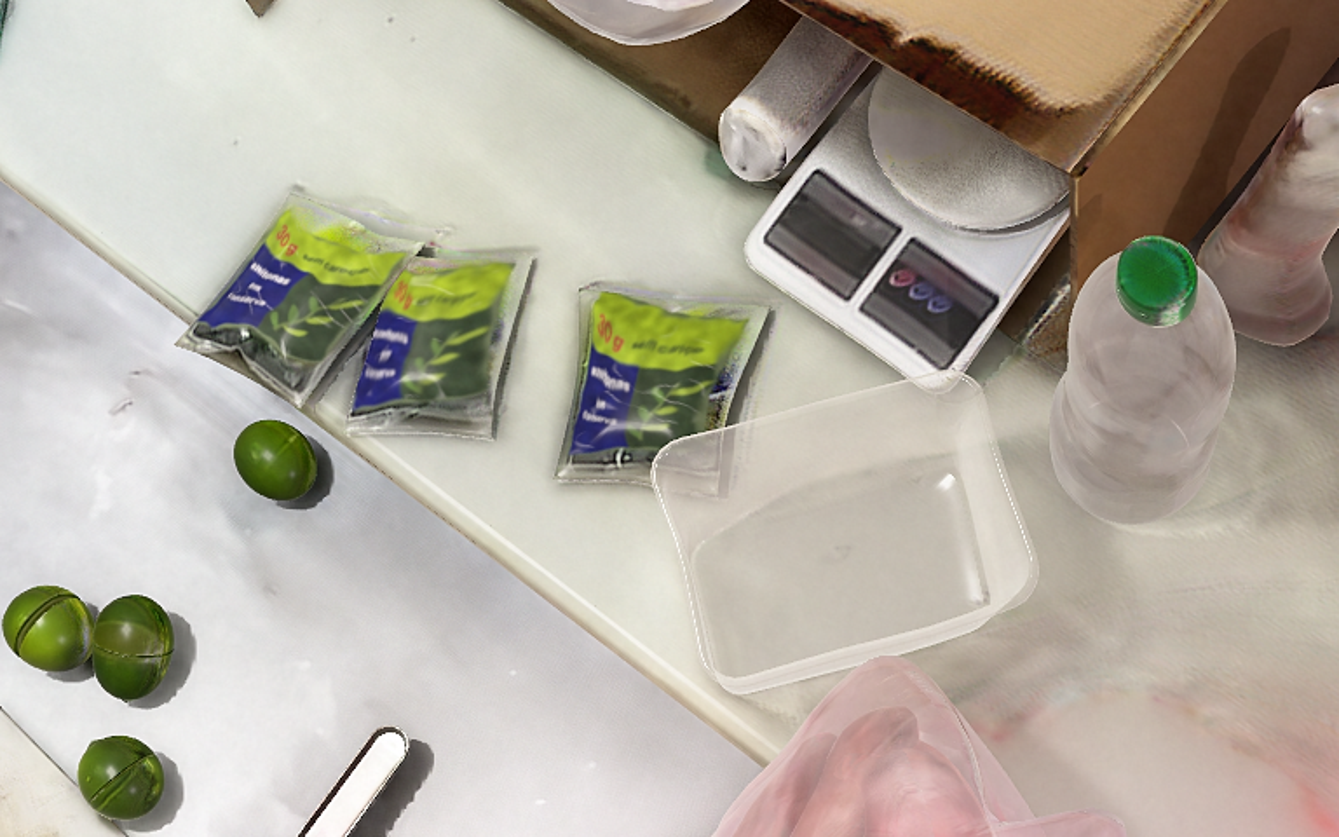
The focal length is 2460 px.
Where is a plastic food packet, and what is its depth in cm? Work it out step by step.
Position in the image: (288, 328)
Endpoints: (239, 373), (355, 220)
Size in pixels = √((355 − 239)² + (373 − 220)²) = 192 px
Real size ≈ 11.9 cm
Depth = focal length × real size / size in pixels = 2460 × 11.9 / 192 = 152.5 cm
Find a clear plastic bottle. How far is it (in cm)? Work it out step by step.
Position in the image: (1151, 412)
Endpoints: (1063, 373), (1225, 410)
Size in pixels = √((1225 − 1063)² + (410 − 373)²) = 166 px
Real size ≈ 8.7 cm
Depth = focal length × real size / size in pixels = 2460 × 8.7 / 166 = 128.9 cm
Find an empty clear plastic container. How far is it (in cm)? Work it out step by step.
Position in the image: (797, 586)
Endpoints: (681, 575), (1011, 487)
Size in pixels = √((1011 − 681)² + (575 − 487)²) = 342 px
Real size ≈ 20.0 cm
Depth = focal length × real size / size in pixels = 2460 × 20.0 / 342 = 143.9 cm
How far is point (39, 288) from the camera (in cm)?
167.8
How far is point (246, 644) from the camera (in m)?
1.570
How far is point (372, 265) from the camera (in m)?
1.513
